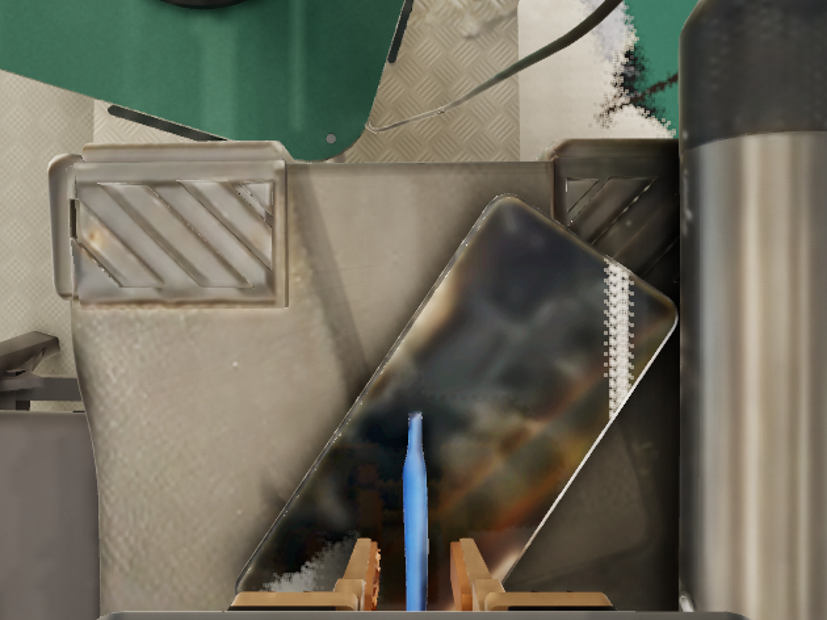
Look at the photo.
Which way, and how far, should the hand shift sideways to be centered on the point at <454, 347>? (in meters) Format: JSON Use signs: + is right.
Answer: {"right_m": 0.013}
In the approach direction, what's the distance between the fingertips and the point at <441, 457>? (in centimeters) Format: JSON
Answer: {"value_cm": 0.7}
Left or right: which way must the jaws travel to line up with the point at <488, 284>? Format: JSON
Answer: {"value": "right"}
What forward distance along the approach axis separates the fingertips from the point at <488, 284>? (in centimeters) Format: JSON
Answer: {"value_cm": 0.8}
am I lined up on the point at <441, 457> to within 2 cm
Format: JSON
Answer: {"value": false}
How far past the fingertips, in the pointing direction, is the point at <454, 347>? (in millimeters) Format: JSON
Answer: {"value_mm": 8}
